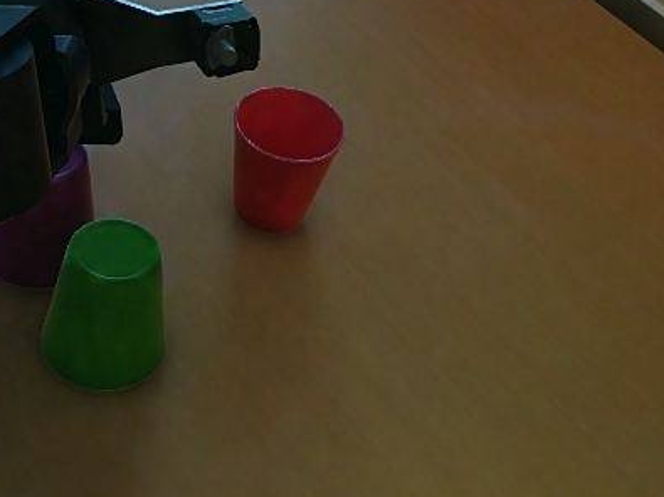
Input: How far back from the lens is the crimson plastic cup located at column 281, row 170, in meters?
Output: Approximately 0.702 metres.
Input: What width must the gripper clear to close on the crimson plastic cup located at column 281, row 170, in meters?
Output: Approximately 0.068 metres.
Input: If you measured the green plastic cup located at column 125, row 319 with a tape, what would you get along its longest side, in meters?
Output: Approximately 0.103 metres.
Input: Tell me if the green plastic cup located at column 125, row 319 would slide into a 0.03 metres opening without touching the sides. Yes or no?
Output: No.
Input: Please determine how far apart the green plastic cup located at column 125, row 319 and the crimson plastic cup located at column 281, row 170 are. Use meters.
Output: Approximately 0.154 metres.
